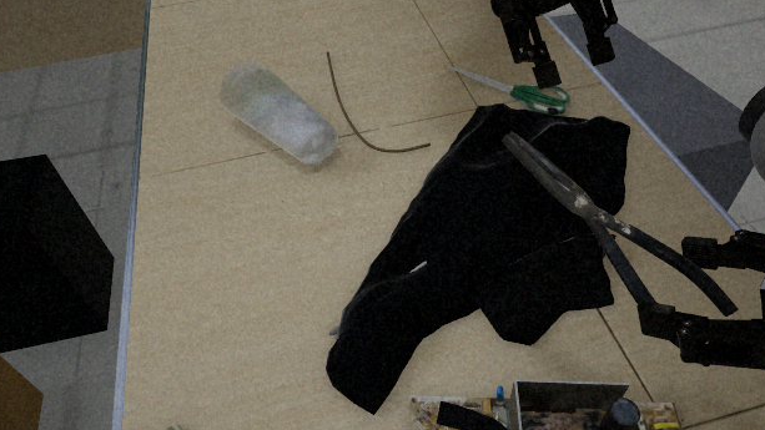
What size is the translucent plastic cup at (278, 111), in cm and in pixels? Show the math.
Real size ~ 16.1 cm
Endpoints: (227, 73), (333, 153)
Apparent size = sqrt((333 - 227)**2 + (153 - 73)**2) = 133 px
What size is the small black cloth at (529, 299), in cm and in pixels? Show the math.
Real size ~ 12.0 cm
Endpoints: (489, 320), (602, 263)
Apparent size = sqrt((602 - 489)**2 + (320 - 263)**2) = 127 px
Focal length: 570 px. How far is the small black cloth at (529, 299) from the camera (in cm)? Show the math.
Distance from the camera = focal length * real size / apparent size = 570 * 12.0 / 127 = 53.9 cm
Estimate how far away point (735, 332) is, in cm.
27.3
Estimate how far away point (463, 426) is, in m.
0.439
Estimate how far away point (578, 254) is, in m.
0.530
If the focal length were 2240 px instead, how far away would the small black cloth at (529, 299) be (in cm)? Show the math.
Distance from the camera = focal length * real size / apparent size = 2240 * 12.0 / 127 = 211.7 cm
